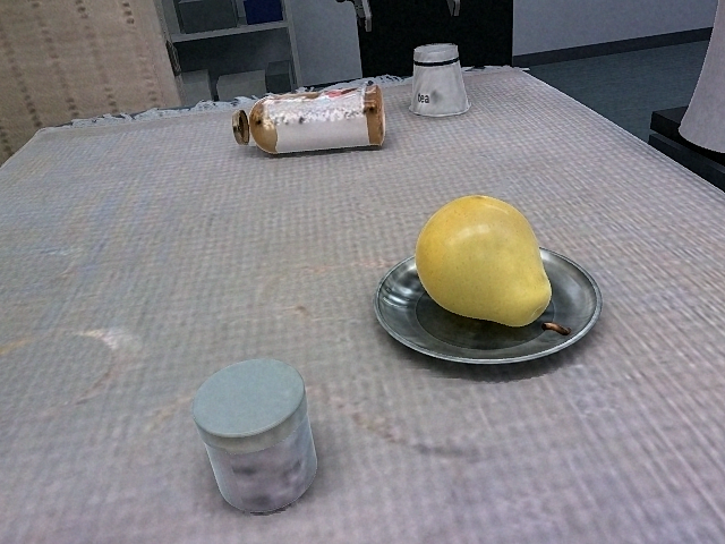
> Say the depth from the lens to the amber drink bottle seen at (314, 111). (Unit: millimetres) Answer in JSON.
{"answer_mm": 655}
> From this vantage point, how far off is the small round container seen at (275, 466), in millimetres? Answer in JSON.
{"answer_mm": 264}
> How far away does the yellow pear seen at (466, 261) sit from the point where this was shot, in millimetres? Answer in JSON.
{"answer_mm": 345}
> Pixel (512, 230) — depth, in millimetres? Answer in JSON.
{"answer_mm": 349}
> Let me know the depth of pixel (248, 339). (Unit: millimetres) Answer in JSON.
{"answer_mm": 394}
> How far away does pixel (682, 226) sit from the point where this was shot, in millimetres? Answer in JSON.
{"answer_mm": 460}
